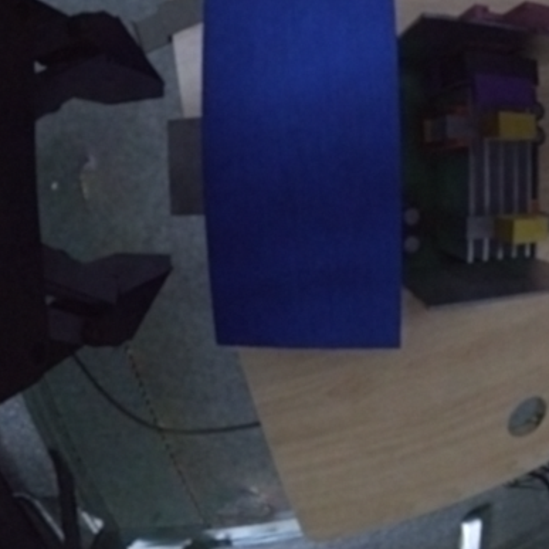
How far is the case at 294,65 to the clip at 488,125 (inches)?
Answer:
Approximately 5.2 inches
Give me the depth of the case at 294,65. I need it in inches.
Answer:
Approximately 5.7 inches
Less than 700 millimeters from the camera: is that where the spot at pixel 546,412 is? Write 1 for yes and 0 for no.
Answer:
1
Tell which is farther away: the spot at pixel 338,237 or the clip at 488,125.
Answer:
The clip at 488,125
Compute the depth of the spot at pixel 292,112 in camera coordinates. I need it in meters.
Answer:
Approximately 0.150 meters
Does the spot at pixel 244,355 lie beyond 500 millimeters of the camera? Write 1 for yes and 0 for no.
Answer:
0
